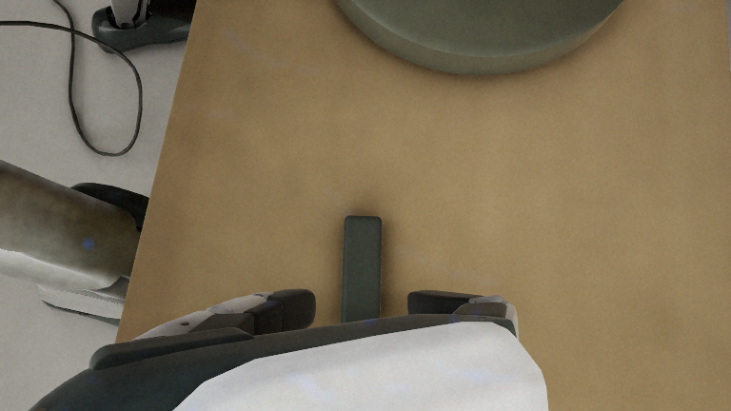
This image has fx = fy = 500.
Q: If I drew a straight line from the dark rectangular bar @ column 362, row 254 to point column 684, row 43, how long would it be, in cm?
A: roughly 23.7 centimeters
Q: If I drew a straight line from point column 491, row 71 to point column 491, row 278, how long would it be, in cm?
A: roughly 11.7 centimeters
Q: If I drew a straight line from point column 452, row 221 to point column 722, row 400, how long would it be, in cm?
A: roughly 16.2 centimeters
Q: If I drew a straight line from point column 697, row 244 to point column 312, row 269, how long would it be, in cm?
A: roughly 20.9 centimeters
Q: Quick one: depth of point column 491, row 278, in cm?
A: Roughly 26.6 centimeters.
